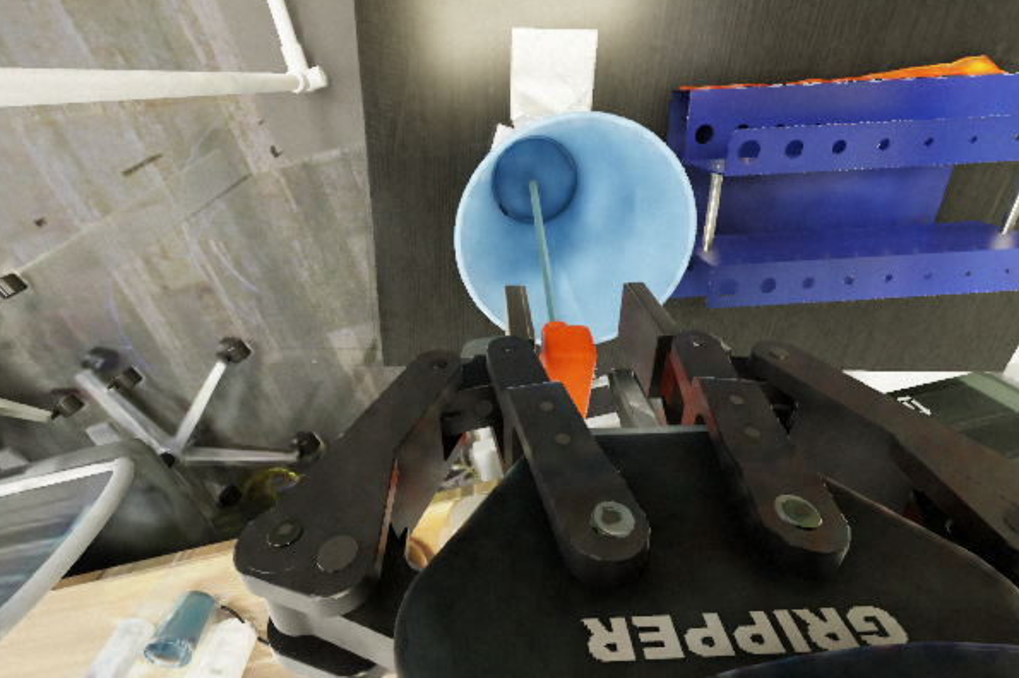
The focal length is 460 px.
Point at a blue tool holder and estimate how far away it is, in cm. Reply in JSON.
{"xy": [762, 228], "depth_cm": 31.2}
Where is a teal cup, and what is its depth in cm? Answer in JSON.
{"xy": [161, 649], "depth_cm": 79.0}
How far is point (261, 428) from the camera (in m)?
1.533
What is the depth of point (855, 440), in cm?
9.3
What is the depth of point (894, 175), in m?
0.300
